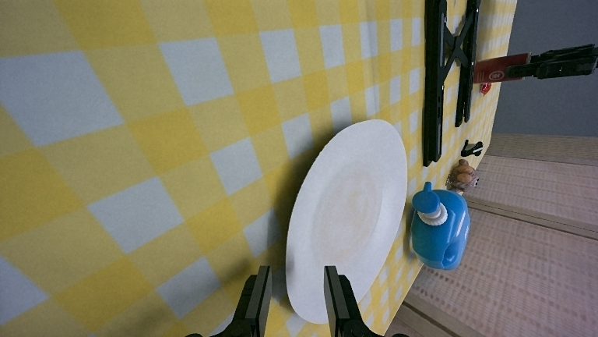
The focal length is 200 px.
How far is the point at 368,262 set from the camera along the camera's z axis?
253mm

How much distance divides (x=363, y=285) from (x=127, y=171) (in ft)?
0.846

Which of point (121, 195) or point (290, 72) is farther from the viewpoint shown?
point (290, 72)

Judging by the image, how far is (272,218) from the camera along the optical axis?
150 mm

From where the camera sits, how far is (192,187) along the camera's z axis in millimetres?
108

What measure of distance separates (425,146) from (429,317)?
13.93 inches

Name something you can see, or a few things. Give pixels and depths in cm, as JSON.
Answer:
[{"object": "white plate", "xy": [358, 211], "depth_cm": 22.7}, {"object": "plush keychain", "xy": [466, 175], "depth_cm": 46.9}, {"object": "black staple remover", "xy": [465, 150], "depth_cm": 53.2}, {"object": "blue detergent bottle", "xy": [423, 201], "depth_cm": 28.9}, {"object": "black folding laptop stand", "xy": [468, 57], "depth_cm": 38.9}]

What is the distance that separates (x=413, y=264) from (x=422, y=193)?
0.750 feet

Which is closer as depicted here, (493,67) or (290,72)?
(290,72)

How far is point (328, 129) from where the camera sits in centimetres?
17.4

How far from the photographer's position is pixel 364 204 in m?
0.234

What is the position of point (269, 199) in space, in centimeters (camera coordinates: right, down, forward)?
(-2.1, 2.2, 14.4)

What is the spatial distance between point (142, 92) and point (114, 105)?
0.012 m

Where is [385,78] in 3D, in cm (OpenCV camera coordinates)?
(9.4, -9.8, 22.0)

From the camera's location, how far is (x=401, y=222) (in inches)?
13.34

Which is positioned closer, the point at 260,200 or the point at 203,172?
the point at 203,172

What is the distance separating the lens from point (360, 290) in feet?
0.783

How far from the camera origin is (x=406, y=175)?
0.262m
